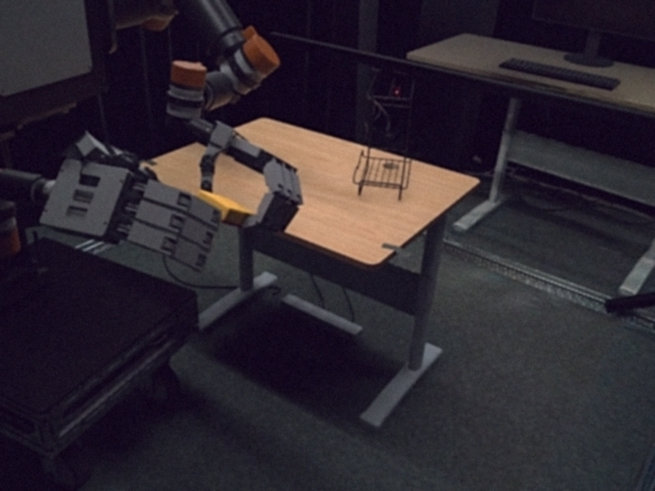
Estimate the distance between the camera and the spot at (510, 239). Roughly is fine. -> 9 ft
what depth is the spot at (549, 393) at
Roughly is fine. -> 7 ft
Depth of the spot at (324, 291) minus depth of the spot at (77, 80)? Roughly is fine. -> 4 ft
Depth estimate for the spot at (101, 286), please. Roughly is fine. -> 6 ft
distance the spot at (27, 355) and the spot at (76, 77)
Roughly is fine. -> 2 ft
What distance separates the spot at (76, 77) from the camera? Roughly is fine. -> 4 ft
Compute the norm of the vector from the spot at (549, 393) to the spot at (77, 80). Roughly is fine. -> 5 ft
